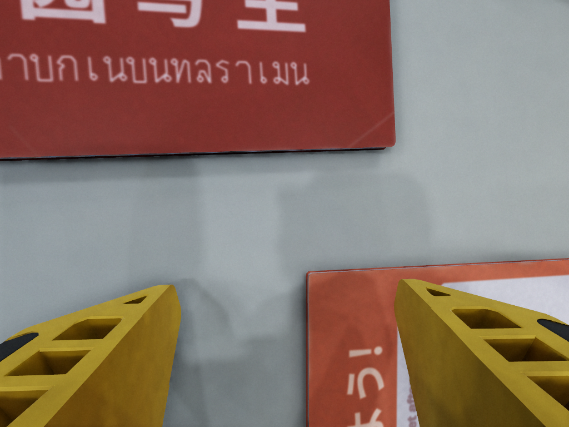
Please tell me the depth of point column 292, row 346 as seen from the camera. Give it in millimeters. Write numbers in words.
one hundred fourteen millimetres
Is point column 556, row 187 nearer to the camera than point column 36, row 302, or the other way round?
point column 36, row 302
Q: distance between point column 188, row 175 and point column 116, row 183 (millimeters)? Write numbers in words.
twenty-three millimetres
Given 40 millimetres, is point column 116, row 183 nearer the camera than that? True or false?
false
Compute the norm of the vector from point column 556, row 187 to point column 213, row 415. Give it in millimeters. Write numbers in words.
one hundred seventy-four millimetres
What depth would a depth sensor at the camera report for point column 213, row 415 (millimeters)? Write numbers in words.
one hundred nine millimetres
What's the distance from my viewpoint to point column 263, row 330 (millimeters)? Write numbers in words.
one hundred twelve millimetres
